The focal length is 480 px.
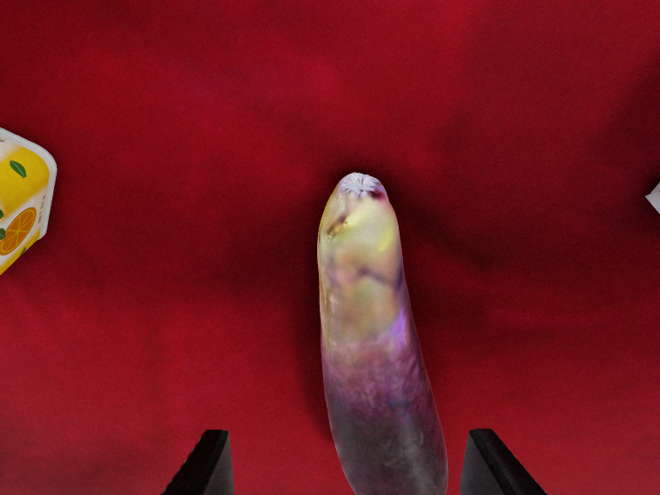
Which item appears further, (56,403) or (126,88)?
(56,403)

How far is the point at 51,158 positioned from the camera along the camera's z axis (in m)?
0.161

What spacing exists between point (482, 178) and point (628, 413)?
0.437 ft

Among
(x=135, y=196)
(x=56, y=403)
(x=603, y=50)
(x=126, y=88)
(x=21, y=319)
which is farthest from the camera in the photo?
(x=56, y=403)

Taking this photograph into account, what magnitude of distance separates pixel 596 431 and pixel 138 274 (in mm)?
207

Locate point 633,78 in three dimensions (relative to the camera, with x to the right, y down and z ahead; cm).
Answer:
(8.0, -4.5, 12.8)

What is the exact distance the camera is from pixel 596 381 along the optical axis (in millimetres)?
196

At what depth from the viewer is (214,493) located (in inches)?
4.12

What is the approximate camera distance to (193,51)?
137 mm

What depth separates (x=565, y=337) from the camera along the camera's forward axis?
18.4 cm

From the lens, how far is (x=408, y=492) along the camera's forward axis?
0.182 meters

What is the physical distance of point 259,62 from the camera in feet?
0.448

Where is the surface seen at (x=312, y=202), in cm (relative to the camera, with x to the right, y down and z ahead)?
(-0.6, -1.5, 16.1)

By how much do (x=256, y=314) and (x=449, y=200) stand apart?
0.293 ft

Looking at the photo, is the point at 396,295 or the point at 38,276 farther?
the point at 38,276

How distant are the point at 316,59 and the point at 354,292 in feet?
0.222

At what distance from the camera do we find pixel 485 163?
5.77 inches
